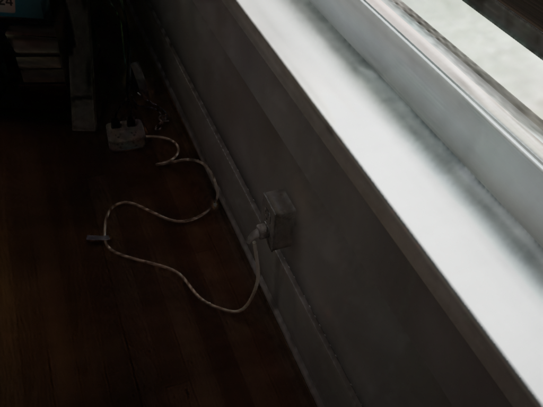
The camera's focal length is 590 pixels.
Q: I'd like to know which is nearer the camera: the point at (225, 144) or the wall socket at (283, 214).
A: Comparing how far the point at (225, 144) and the wall socket at (283, 214) are from the camera, the nearer is the wall socket at (283, 214).
Q: distance camera the plug at (260, 233)
In meters, please.
A: Relative to the camera, the plug at (260, 233) sits at a depth of 1.16 metres.
Q: What is the depth value of the point at (170, 315), in meters?
A: The point at (170, 315) is at a depth of 1.33 metres.
Q: Say whether the point at (266, 40) sits closer to the lens than the point at (250, 353) does. (Y/N)
A: Y
Q: I want to know how far the point at (255, 169) is from the camera. In meters, please.
A: The photo places the point at (255, 169) at a depth of 1.31 metres.
Q: In this picture, how far from the camera is the point at (216, 256), in meters?
A: The distance from the camera to the point at (216, 256) is 1.46 metres.
Q: Camera distance of the point at (218, 68), in meters?
A: Measured from the camera, the point at (218, 68) is 1.42 metres away.
